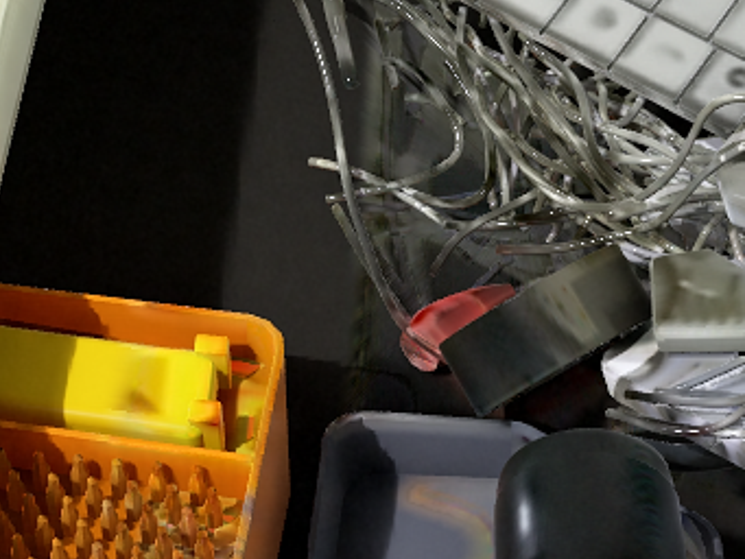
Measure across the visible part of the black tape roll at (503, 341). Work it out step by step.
True size ≈ 4.4 cm
Opposite edges: (457, 380), (637, 277)
Size in pixels = √((637 − 457)² + (380 − 277)²) = 207 px
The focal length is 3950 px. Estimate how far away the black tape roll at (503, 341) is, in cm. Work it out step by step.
Depth = focal length × true size ÷ size in pixels = 3950 × 4.4 ÷ 207 = 84.0 cm
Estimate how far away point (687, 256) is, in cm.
83.3
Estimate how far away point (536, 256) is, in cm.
89.1
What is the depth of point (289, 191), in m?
0.912
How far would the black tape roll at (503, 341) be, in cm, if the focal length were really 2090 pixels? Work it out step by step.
Depth = focal length × true size ÷ size in pixels = 2090 × 4.4 ÷ 207 = 44.4 cm
